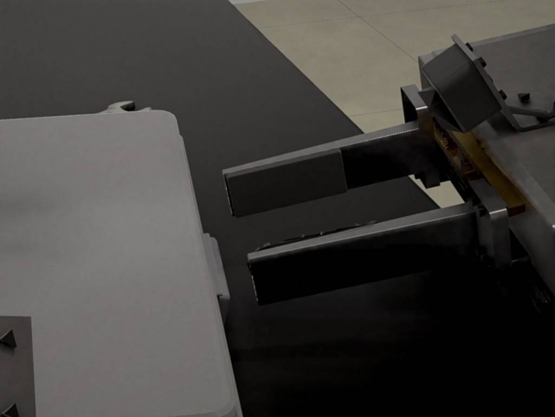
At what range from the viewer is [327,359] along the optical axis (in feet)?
1.469

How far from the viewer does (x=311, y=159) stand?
0.492 m

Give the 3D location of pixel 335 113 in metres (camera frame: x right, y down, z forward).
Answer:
(0.031, -0.051, 0.658)

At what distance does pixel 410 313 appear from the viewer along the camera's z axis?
0.476 metres

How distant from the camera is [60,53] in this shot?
29.32 inches

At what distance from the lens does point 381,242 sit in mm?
433

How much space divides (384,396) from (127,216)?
12.1 cm

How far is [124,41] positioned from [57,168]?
0.271 m

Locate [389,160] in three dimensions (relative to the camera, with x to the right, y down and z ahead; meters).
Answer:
(0.046, -0.020, 0.502)

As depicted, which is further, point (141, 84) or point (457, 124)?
point (141, 84)

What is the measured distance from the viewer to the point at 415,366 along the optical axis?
1.456 feet

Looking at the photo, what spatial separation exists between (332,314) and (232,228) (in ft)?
0.272

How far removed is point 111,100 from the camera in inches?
26.62

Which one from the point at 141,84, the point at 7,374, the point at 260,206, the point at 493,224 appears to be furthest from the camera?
the point at 141,84

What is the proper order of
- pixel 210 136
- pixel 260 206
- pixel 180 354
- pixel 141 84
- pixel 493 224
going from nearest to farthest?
pixel 180 354 → pixel 493 224 → pixel 260 206 → pixel 210 136 → pixel 141 84

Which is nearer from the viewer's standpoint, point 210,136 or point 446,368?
point 446,368

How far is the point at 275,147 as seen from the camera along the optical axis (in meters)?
0.618

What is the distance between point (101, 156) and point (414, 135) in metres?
0.133

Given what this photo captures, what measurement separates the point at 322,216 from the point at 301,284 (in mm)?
116

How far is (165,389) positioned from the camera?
0.367 meters

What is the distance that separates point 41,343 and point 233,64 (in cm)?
36.3

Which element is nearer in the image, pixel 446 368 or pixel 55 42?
pixel 446 368

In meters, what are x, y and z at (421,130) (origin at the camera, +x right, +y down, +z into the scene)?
(0.059, -0.032, 0.498)
